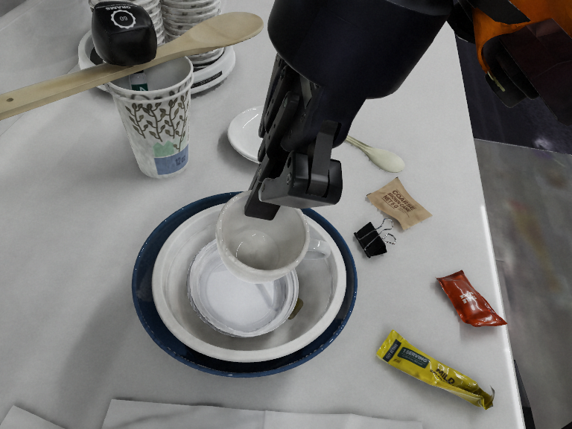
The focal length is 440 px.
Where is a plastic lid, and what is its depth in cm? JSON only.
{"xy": [223, 302], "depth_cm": 37.5}
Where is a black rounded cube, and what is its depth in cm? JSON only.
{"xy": [117, 27], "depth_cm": 38.8}
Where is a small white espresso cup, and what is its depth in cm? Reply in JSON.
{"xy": [253, 259], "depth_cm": 32.7}
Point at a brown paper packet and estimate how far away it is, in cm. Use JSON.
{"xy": [401, 205], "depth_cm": 50.0}
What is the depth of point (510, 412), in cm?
35.3
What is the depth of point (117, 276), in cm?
41.6
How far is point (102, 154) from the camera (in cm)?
53.3
